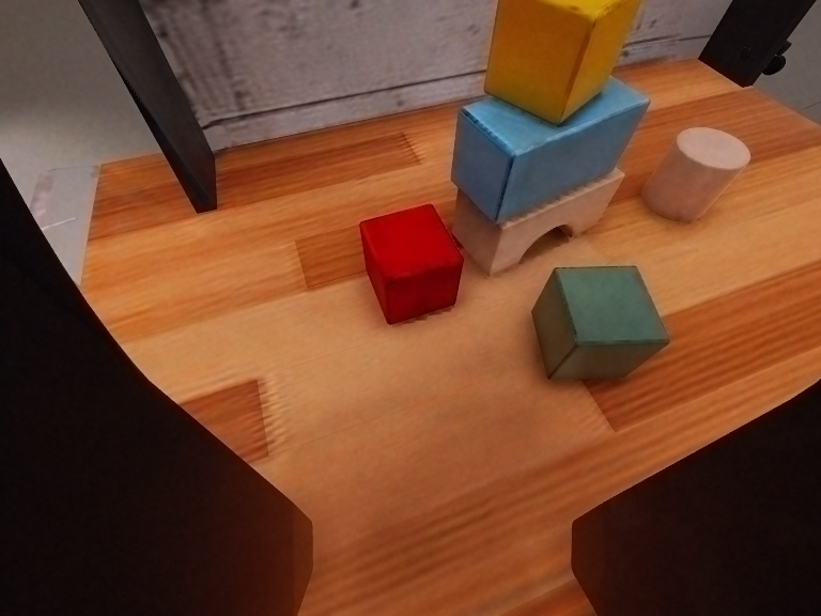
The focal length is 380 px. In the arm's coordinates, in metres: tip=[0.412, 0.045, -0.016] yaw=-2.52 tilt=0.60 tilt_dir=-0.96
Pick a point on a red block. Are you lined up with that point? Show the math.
Red block: pixel (424, 271)
Where the gripper would land if lowered straight down: (435, 543)
Offset right in the picture ~ -0.002 m
Offset up in the picture ~ 0.076 m
Picture right, in the arm's axes = (cos(yaw), sin(yaw)) = (cos(-2.52), sin(-2.52)) = (-0.813, -0.582)
Picture up, in the arm's axes = (-sin(yaw), cos(yaw)) = (0.582, -0.813)
Move = offset right * picture right + offset up * picture up = -0.002 * (-0.813, -0.582) + 0.076 * (0.582, -0.813) = (0.046, -0.061) m
Goal = tip + move = (0.412, 0.045) + (0.046, -0.061) = (0.458, -0.016) m
Length of the move = sqrt(0.046**2 + (-0.061)**2) = 0.076 m
Lined up (within 0.02 m)? 0.076 >= 0.02, so no
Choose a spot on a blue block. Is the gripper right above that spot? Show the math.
Blue block: pixel (526, 166)
Where the gripper would land if lowered straight down: (435, 543)
Offset right in the picture ~ 0.029 m
Offset up in the picture ~ 0.099 m
Picture right, in the arm's axes = (cos(yaw), sin(yaw)) = (cos(-2.52), sin(-2.52)) = (-0.813, -0.582)
Picture up, in the arm's axes = (-sin(yaw), cos(yaw)) = (0.582, -0.813)
Move = offset right * picture right + offset up * picture up = 0.029 * (-0.813, -0.582) + 0.099 * (0.582, -0.813) = (0.034, -0.097) m
Goal = tip + move = (0.412, 0.045) + (0.034, -0.097) = (0.446, -0.052) m
Length of the move = sqrt(0.034**2 + (-0.097)**2) = 0.103 m
Lined up (within 0.02 m)? 0.103 >= 0.02, so no
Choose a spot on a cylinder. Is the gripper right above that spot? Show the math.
Cylinder: pixel (703, 167)
Where the gripper would land if lowered straight down: (435, 543)
Offset right in the picture ~ 0.113 m
Offset up in the picture ~ 0.131 m
Picture right, in the arm's axes = (cos(yaw), sin(yaw)) = (cos(-2.52), sin(-2.52)) = (-0.813, -0.582)
Picture up, in the arm's axes = (-sin(yaw), cos(yaw)) = (0.582, -0.813)
Move = offset right * picture right + offset up * picture up = 0.113 * (-0.813, -0.582) + 0.131 * (0.582, -0.813) = (-0.016, -0.172) m
Goal = tip + move = (0.412, 0.045) + (-0.016, -0.172) = (0.396, -0.127) m
Length of the move = sqrt((-0.016)**2 + (-0.172)**2) = 0.173 m
Lined up (within 0.02 m)? 0.173 >= 0.02, so no
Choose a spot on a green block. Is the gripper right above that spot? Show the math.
Green block: pixel (575, 328)
Where the gripper would land if lowered straight down: (435, 543)
Offset right in the picture ~ 0.043 m
Offset up in the picture ~ 0.054 m
Picture right, in the arm's axes = (cos(yaw), sin(yaw)) = (cos(-2.52), sin(-2.52)) = (-0.813, -0.582)
Picture up, in the arm's axes = (-sin(yaw), cos(yaw)) = (0.582, -0.813)
Move = offset right * picture right + offset up * picture up = 0.043 * (-0.813, -0.582) + 0.054 * (0.582, -0.813) = (-0.004, -0.069) m
Goal = tip + move = (0.412, 0.045) + (-0.004, -0.069) = (0.408, -0.024) m
Length of the move = sqrt((-0.004)**2 + (-0.069)**2) = 0.069 m
Lined up (within 0.02 m)? 0.069 >= 0.02, so no
